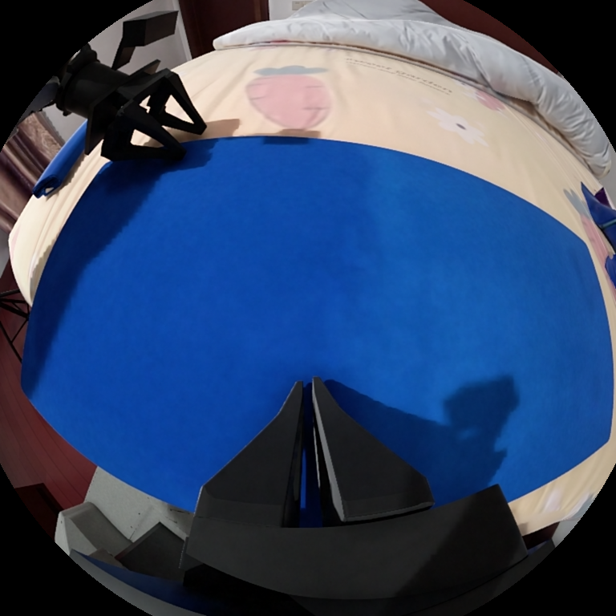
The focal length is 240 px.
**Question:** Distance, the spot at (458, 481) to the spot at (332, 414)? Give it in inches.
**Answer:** About 4.4 in apart.

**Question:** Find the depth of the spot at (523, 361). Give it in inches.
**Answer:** The spot at (523, 361) sits about 4.7 in away.

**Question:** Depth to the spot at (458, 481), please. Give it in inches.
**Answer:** It's about 3.8 in away.

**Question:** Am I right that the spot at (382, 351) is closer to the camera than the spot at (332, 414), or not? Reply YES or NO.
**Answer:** NO

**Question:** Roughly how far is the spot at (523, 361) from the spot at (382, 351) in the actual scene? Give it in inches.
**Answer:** Around 4.6 in.

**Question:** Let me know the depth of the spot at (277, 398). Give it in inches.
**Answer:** Somewhere near 4.5 in.

